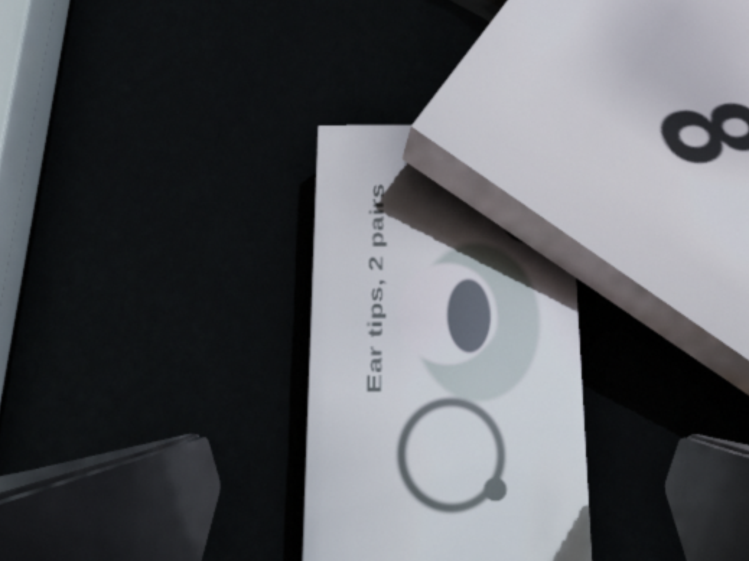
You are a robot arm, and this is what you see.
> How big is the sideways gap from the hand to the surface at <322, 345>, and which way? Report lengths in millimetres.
Something like 21 mm to the left.
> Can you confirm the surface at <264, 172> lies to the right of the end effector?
no
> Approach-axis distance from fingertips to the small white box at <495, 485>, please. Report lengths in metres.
The small white box at <495, 485> is 0.01 m ahead.
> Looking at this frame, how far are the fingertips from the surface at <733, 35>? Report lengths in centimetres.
The gap is 10 cm.
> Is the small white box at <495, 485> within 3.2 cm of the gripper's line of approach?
yes
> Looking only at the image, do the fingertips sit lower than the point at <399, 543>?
No.
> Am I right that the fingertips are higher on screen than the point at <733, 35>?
No.
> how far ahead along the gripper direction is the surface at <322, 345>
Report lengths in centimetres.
3 cm.
